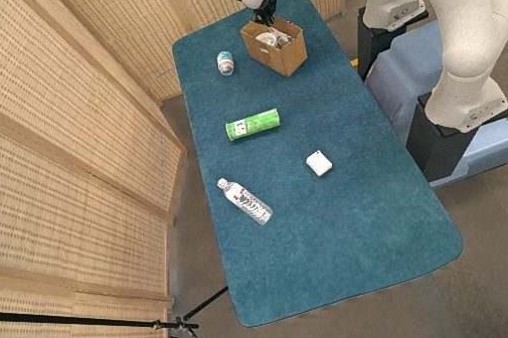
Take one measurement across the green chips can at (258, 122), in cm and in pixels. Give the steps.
True size ≈ 19.7 cm
Edge pixels: (229, 132), (278, 116)
Size in the image = √((278 - 229)² + (132 - 116)²) = 52 px
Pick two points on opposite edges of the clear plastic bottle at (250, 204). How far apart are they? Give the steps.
True size ≈ 20.6 cm
Edge pixels: (223, 184), (269, 218)
Size in the image = √((269 - 223)² + (218 - 184)²) = 57 px
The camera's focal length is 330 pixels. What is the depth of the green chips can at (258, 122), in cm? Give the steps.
Depth = focal length × true size / size in the image = 330 × 19.7 / 52 = 125.0 cm
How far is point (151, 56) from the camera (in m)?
2.169
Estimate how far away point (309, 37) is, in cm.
141.0
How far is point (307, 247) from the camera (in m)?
1.028
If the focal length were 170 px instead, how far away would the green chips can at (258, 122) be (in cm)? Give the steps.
Depth = focal length × true size / size in the image = 170 × 19.7 / 52 = 64.4 cm
